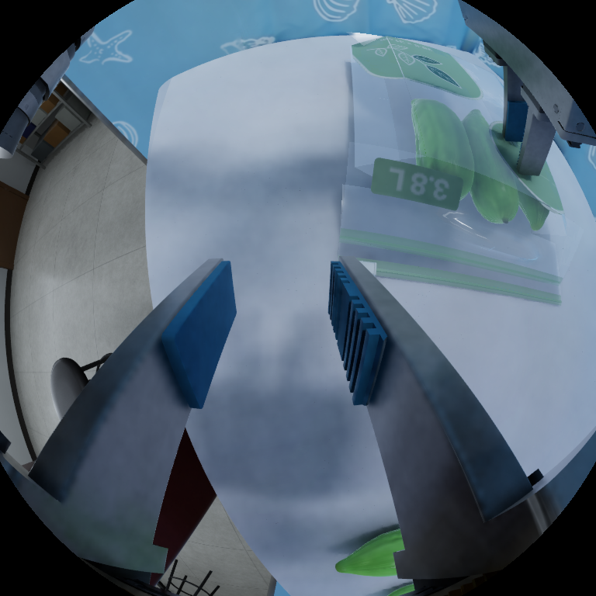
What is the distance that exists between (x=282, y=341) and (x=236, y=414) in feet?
0.220

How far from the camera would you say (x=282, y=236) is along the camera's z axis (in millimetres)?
172

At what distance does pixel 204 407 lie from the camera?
16.0cm

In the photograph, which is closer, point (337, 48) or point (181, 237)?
point (181, 237)

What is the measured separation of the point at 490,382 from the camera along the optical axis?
14.4cm

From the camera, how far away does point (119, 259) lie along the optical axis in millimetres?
1012

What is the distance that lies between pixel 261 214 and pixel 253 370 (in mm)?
119

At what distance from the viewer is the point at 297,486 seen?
0.481 feet

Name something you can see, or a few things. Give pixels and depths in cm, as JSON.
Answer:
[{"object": "clear zipper bag", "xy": [521, 237], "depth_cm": 12.5}]

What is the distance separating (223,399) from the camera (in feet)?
0.525

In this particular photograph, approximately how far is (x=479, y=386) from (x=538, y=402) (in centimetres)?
10.5

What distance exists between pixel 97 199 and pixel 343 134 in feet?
5.845

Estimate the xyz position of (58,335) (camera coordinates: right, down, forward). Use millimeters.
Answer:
(-1672, 263, 1006)

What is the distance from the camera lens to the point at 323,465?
0.148 metres

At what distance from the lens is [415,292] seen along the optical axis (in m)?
0.159

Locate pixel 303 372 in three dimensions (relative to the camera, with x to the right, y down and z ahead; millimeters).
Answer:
(4, 52, 159)

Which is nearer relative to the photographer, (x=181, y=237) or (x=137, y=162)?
(x=181, y=237)

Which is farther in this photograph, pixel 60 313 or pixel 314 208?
pixel 60 313
